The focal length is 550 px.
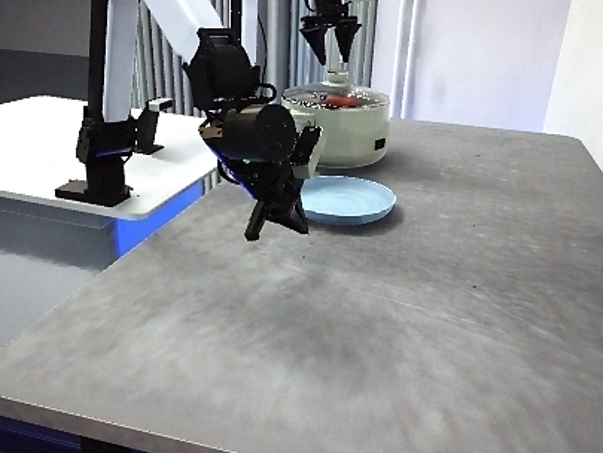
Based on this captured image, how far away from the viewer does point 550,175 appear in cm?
121.2

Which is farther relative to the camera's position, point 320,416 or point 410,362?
point 410,362

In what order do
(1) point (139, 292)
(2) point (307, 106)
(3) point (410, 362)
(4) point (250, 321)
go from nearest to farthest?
(3) point (410, 362), (4) point (250, 321), (1) point (139, 292), (2) point (307, 106)

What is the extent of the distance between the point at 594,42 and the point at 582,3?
0.34 m

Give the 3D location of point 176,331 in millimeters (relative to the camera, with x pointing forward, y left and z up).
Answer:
(616, 140, -118)

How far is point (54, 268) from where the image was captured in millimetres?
1173

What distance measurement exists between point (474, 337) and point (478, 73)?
1810 millimetres

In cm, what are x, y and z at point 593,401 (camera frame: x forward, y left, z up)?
(52.9, -28.7, -17.2)

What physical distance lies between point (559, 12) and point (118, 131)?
1824 millimetres

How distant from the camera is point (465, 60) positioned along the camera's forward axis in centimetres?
219.6

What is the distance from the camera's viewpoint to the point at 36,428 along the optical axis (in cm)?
130.9

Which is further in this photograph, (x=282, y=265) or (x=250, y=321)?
(x=282, y=265)

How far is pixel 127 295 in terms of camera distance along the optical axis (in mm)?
683

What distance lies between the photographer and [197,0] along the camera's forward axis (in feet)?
2.11

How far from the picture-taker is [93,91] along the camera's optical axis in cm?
83.8

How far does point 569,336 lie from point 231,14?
1.08 metres

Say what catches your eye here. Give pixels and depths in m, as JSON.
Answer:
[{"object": "blue plate", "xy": [361, 197], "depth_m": 1.022}, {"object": "clear glass lid", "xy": [325, 96], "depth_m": 1.141}]

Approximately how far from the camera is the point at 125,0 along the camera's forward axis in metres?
0.76
